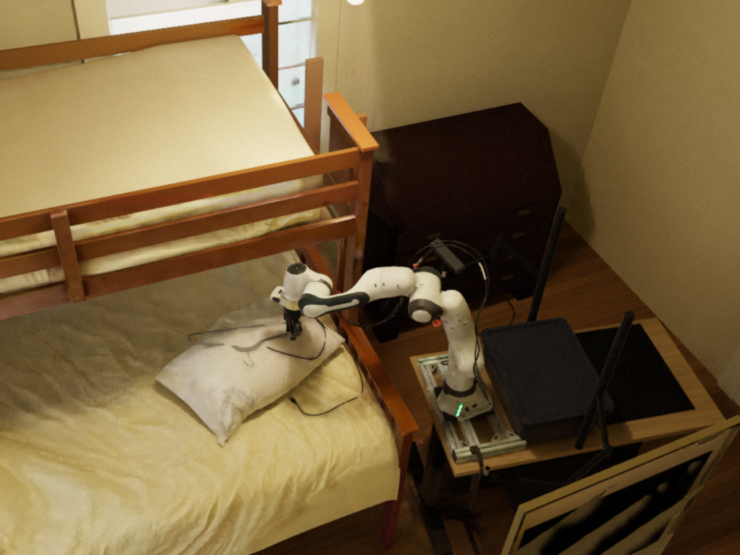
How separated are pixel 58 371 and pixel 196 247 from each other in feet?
3.12

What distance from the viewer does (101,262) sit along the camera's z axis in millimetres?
2800

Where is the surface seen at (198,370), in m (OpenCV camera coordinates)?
(-0.652, 0.353, 3.242)

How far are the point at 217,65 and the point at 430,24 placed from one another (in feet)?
3.90

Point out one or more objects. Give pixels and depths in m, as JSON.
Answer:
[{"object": "bunk bed", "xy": [338, 178], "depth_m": 3.251}, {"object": "white pillow", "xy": [217, 382], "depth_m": 3.203}, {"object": "dark rectangular container", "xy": [536, 354], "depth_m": 3.509}]

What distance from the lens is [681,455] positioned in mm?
1809

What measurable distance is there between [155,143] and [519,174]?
2.08 metres

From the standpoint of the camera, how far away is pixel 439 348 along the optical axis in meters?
4.69

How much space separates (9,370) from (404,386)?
1957 millimetres

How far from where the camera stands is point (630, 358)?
12.319ft

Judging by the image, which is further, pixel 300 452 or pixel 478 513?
pixel 478 513

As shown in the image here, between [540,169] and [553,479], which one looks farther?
[540,169]

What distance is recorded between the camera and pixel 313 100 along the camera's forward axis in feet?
11.40

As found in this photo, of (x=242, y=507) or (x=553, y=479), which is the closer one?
(x=242, y=507)

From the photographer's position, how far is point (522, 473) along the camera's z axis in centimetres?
387.8

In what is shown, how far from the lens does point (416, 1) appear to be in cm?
394.6

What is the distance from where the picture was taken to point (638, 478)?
1783 millimetres

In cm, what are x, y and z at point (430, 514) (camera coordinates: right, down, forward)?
(27.2, 107.1, 384.8)
